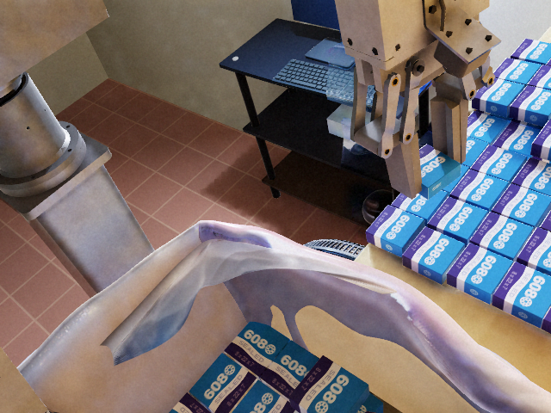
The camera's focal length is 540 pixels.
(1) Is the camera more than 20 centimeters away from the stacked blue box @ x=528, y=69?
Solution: yep
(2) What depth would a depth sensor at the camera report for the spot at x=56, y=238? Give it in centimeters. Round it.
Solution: about 78 centimeters
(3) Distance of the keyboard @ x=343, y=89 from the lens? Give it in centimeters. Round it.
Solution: about 180 centimeters
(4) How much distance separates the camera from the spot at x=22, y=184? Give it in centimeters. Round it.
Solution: about 72 centimeters
